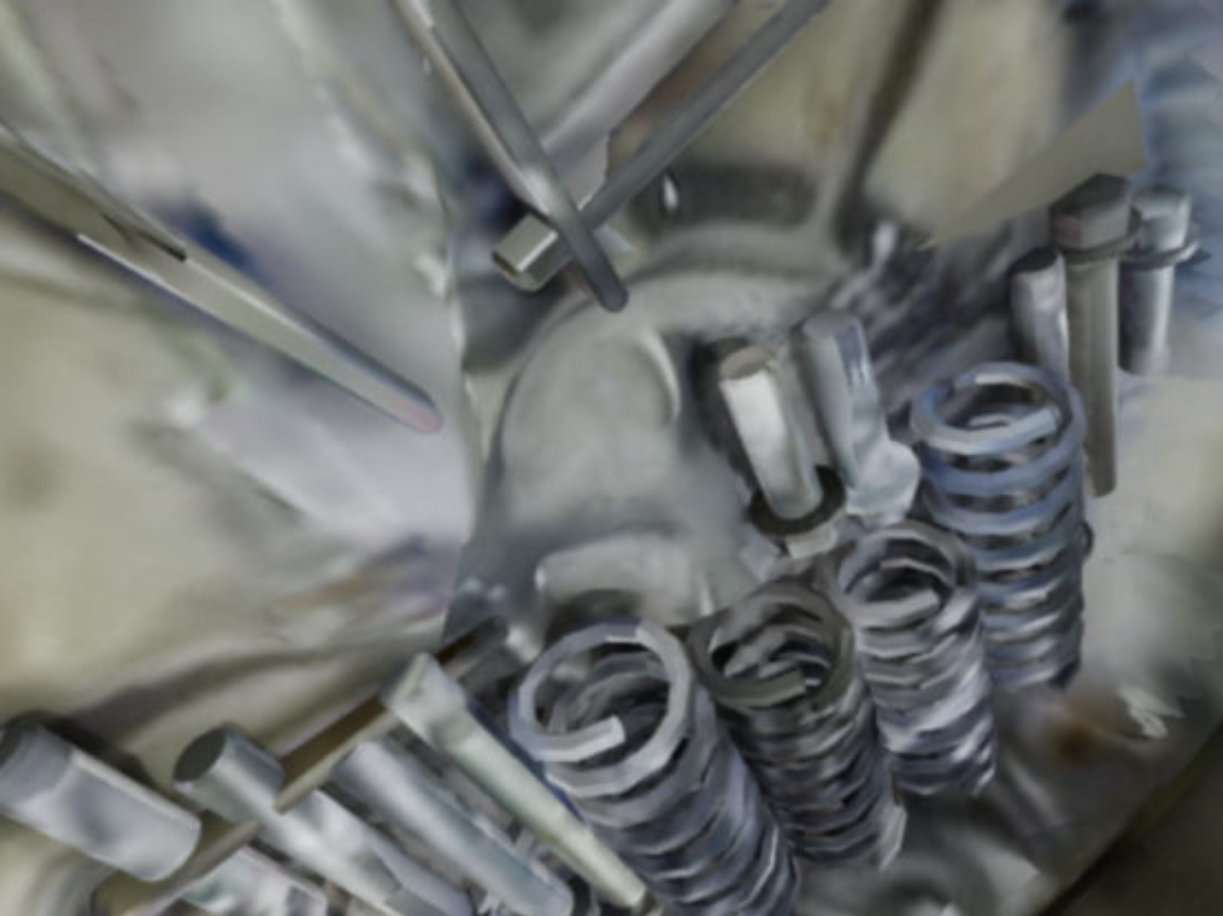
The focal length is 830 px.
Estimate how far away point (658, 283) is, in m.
0.07
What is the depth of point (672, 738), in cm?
6.8
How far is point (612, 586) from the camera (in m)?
0.08
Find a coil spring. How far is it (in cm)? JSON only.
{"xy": [670, 890], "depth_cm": 8.4}
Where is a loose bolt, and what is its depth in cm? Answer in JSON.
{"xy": [842, 352], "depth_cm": 6.7}
